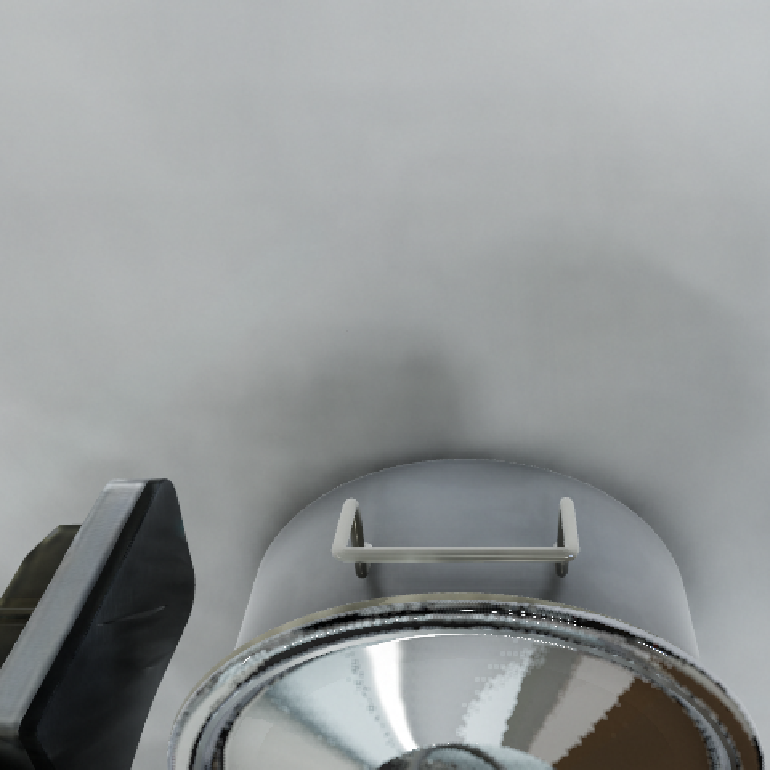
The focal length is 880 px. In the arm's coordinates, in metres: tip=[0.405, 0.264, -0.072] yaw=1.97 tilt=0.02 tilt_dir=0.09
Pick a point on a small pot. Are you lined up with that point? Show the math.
Small pot: pixel (372, 536)
Spot straight below the gripper: (490, 361)
Offset right in the picture ≈ -0.019 m
Offset up in the picture ≈ -0.021 m
Picture right, in the arm's axes = (cos(yaw), sin(yaw)) = (cos(1.97), sin(1.97)) = (-0.389, 0.921)
Picture up, in the arm's axes = (-sin(yaw), cos(yaw)) = (-0.921, -0.389)
Move = offset right × picture right + offset up × picture up = -0.019 × (-0.389, 0.921) + (-0.021) × (-0.921, -0.389) = (0.027, -0.009) m
Goal = tip + move = (0.405, 0.264) + (0.027, -0.009) = (0.432, 0.255) m
Distance to move = √(0.027² + (-0.009)²) = 0.028 m
Lined up (within 0.02 m)? 0.028 ≥ 0.02, so no
